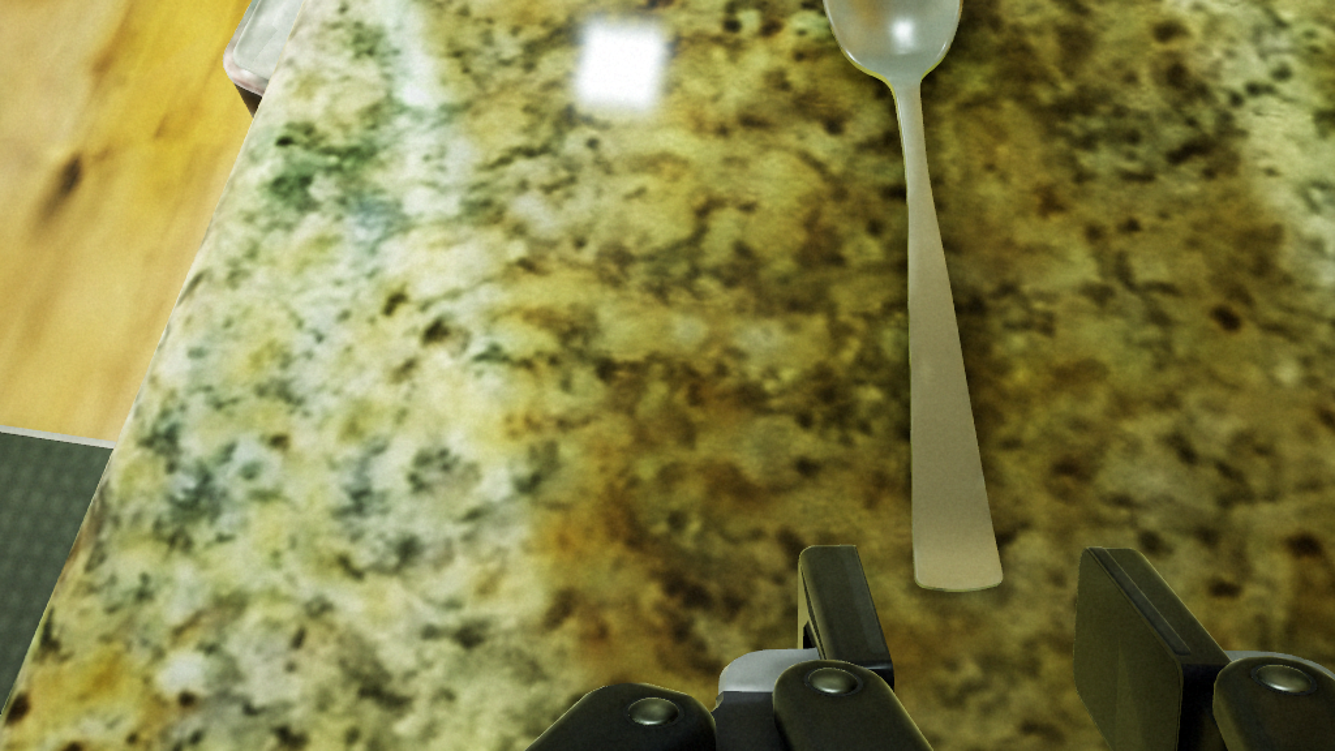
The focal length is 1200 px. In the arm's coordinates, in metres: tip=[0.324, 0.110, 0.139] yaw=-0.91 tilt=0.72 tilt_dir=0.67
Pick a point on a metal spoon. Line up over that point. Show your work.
Metal spoon: at (952, 562)
Spot straight below the gripper: (916, 698)
Offset right in the picture ~ 0.008 m
Offset up in the picture ~ 0.024 m
Picture right, in the arm's axes = (cos(yaw), sin(yaw)) = (cos(-0.91), sin(-0.91)) = (0.614, -0.790)
Picture up, in the arm's axes = (-sin(yaw), cos(yaw)) = (0.790, 0.614)
Move = offset right * picture right + offset up * picture up = 0.008 * (0.614, -0.790) + 0.024 * (0.790, 0.614) = (0.024, 0.008) m
New position = tip + move = (0.324, 0.110) + (0.024, 0.008) = (0.348, 0.118) m
Length of the move = sqrt(0.024**2 + 0.008**2) = 0.025 m
Lined up already (within 0.02 m)? 0.025 >= 0.02, so no
